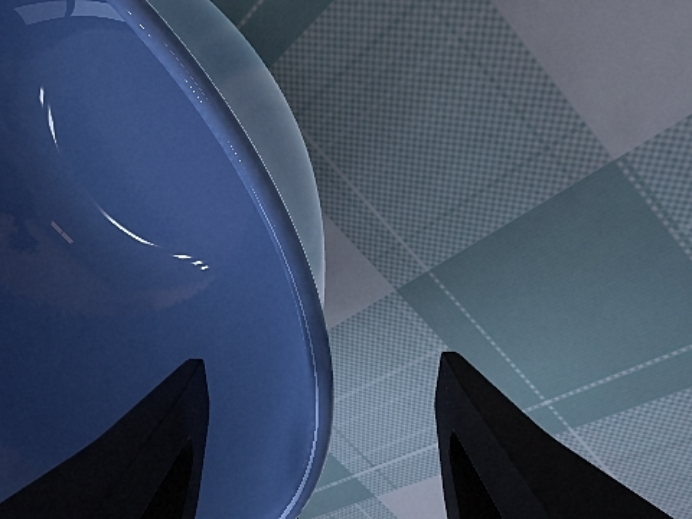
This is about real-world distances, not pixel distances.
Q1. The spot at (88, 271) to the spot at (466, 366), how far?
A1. around 5.9 inches

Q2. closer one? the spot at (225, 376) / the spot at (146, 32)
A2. the spot at (146, 32)

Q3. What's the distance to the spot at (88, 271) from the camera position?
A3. around 8.0 inches

